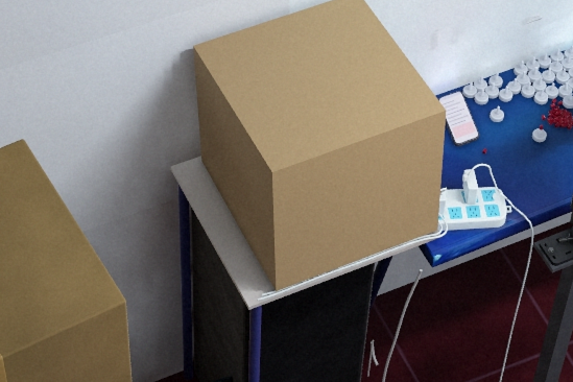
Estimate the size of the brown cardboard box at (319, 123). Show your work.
Actual size ≈ 52.9 cm
Endpoints: (279, 17), (369, 255)
Apparent size = √((369 - 279)² + (255 - 17)²) = 254 px
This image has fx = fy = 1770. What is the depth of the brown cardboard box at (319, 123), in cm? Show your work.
Depth = focal length × actual size / apparent size = 1770 × 52.9 / 254 = 368.6 cm
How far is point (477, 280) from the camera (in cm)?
477.0
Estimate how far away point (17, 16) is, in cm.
337.5
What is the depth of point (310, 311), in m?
3.95
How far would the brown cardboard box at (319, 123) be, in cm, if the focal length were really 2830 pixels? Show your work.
Depth = focal length × actual size / apparent size = 2830 × 52.9 / 254 = 589.4 cm
